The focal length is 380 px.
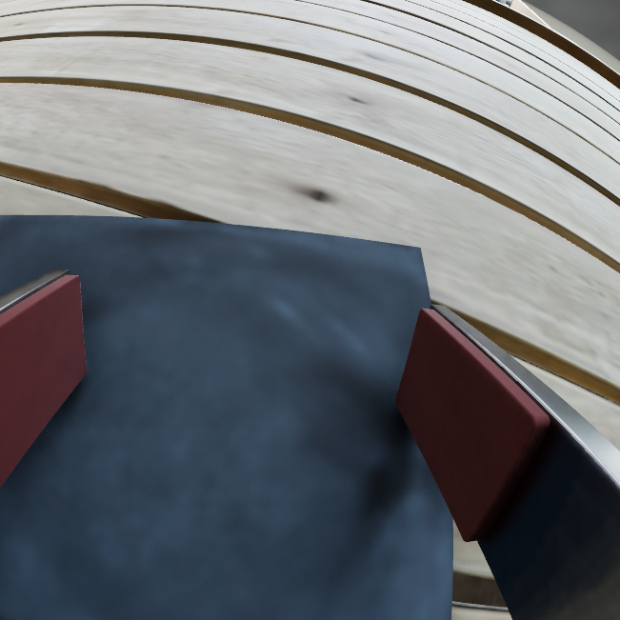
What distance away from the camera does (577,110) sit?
0.257m

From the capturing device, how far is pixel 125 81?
146 mm

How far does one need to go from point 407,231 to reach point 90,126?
129mm

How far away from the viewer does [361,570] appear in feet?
0.216

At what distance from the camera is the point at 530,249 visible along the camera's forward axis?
0.132m

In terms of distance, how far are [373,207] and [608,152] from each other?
25.3 centimetres

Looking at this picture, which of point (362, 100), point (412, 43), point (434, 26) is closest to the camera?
point (362, 100)

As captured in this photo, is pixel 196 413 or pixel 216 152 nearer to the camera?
pixel 196 413

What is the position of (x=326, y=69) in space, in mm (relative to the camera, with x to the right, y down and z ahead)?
(14, -127, 176)

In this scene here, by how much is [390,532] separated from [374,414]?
27 millimetres

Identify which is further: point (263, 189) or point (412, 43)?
point (412, 43)

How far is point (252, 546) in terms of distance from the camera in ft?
0.214

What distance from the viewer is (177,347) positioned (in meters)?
0.084

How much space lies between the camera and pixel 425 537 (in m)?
0.072

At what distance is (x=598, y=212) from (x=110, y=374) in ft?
0.764

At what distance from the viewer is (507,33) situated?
358mm

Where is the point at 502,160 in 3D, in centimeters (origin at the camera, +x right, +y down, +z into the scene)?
(9.6, -7.1, 16.2)

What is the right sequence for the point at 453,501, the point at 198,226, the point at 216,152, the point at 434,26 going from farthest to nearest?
the point at 434,26 → the point at 216,152 → the point at 198,226 → the point at 453,501

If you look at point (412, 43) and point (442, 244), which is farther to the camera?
point (412, 43)

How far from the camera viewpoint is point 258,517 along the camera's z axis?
6.9cm

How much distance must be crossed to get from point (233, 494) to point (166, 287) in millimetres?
53

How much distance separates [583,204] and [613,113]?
0.308m

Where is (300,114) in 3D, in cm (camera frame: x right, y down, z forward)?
(-0.1, -8.1, 14.6)
